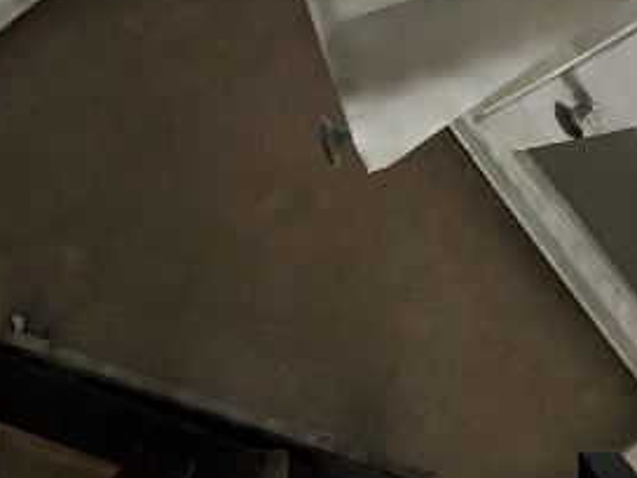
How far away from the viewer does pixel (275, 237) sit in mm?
~1108 millimeters

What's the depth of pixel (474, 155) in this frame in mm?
~1069 millimeters

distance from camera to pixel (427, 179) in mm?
~1086 millimeters

